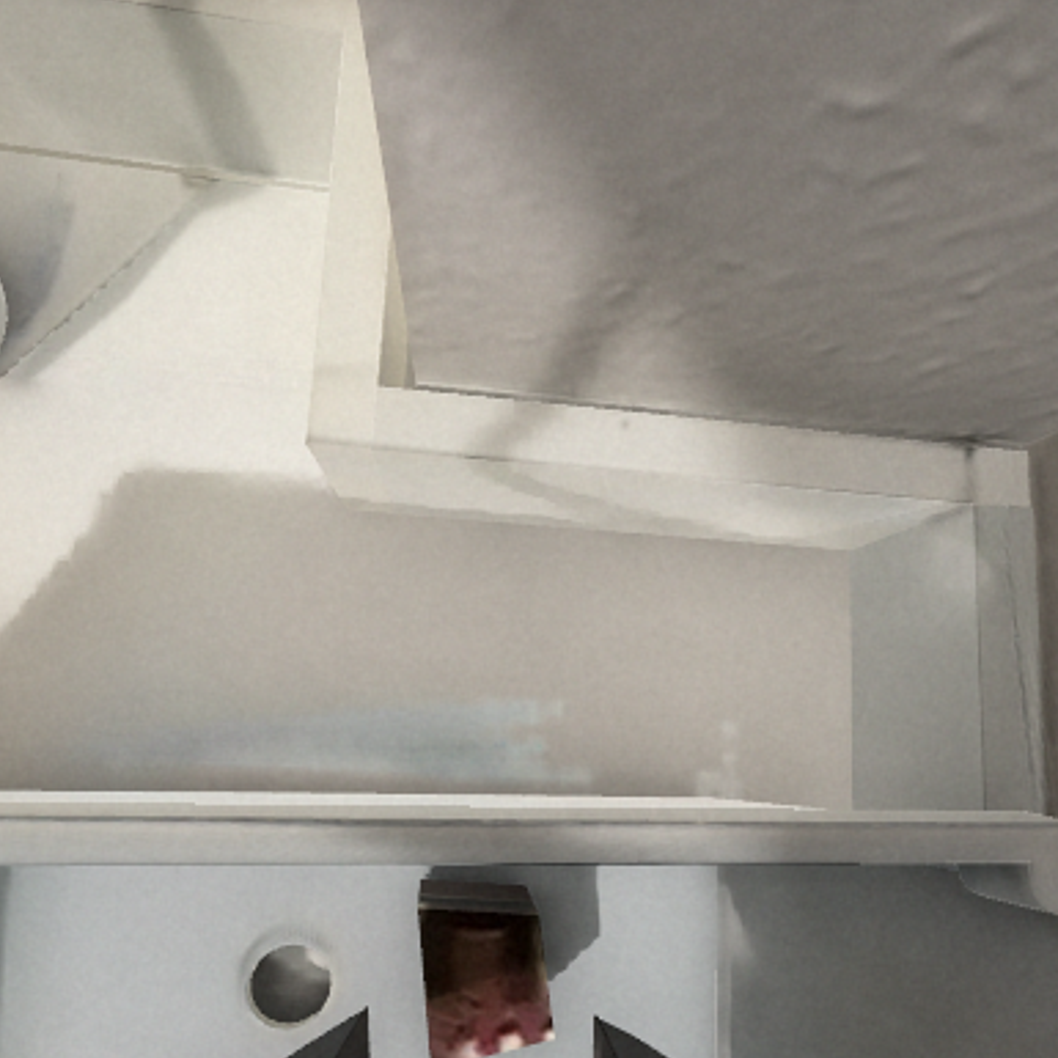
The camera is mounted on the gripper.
Q1. gripper aperture needed for the small block located at (460, 935) in cm?
A1. 2.9

Q2. How far is the small block located at (460, 935) from where the picture was taken in cm?
A2. 15.3

